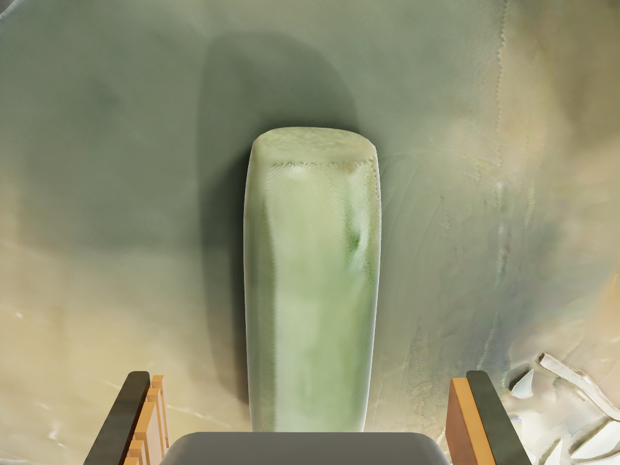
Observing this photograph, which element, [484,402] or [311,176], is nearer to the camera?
[484,402]

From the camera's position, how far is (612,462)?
0.26 m

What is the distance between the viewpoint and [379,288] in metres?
0.21

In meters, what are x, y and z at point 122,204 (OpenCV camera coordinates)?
(-0.052, -0.008, 0.195)

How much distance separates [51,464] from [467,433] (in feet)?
0.65

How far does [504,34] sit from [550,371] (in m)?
0.12

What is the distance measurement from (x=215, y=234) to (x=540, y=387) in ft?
0.41

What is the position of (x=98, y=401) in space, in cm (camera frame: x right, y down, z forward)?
(-7.4, 5.9, 24.4)

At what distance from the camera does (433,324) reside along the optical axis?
0.730 feet

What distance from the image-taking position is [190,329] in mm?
223

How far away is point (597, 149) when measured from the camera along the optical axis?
185 millimetres

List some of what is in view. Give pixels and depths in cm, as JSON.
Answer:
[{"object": "wood chip", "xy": [606, 441], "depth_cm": 25.3}]

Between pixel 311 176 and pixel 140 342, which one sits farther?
pixel 140 342

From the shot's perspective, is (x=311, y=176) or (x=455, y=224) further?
(x=455, y=224)

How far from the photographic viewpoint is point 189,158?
0.19 metres

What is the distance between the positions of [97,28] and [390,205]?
3.48 inches

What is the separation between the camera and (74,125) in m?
0.18

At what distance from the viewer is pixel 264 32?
16.6cm
